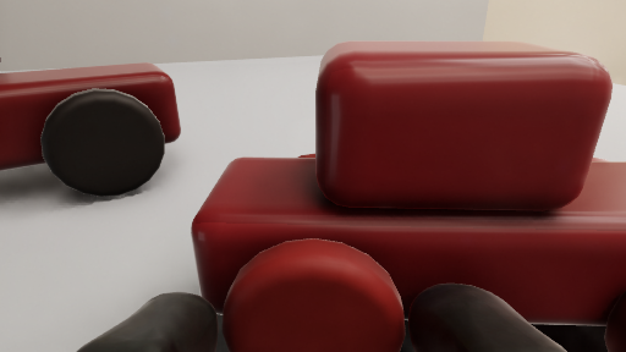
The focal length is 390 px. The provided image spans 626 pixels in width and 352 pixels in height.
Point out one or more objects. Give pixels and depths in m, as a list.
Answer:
- red toy vehicle (84,117): 0.151 m

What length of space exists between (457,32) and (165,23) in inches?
19.05

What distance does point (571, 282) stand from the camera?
0.08m

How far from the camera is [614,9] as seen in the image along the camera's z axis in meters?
0.92

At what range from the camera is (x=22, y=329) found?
10.1 cm

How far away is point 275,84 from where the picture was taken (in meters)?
0.41

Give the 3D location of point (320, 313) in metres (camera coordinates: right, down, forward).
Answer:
(0.001, 0.025, 0.069)

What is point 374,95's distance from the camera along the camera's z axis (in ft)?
0.21

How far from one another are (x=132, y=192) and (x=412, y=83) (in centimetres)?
15.0

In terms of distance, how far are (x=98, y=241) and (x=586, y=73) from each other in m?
0.15

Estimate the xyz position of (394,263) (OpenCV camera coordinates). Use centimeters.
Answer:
(1.6, 1.7, 7.6)

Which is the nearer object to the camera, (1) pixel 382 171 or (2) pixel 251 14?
(1) pixel 382 171

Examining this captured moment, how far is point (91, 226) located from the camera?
148 millimetres

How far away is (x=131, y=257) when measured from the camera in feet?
0.43

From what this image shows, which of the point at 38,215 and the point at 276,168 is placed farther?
the point at 38,215

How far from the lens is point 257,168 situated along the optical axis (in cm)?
9.6

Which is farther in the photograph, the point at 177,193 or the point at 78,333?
the point at 177,193

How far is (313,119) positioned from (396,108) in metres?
0.22
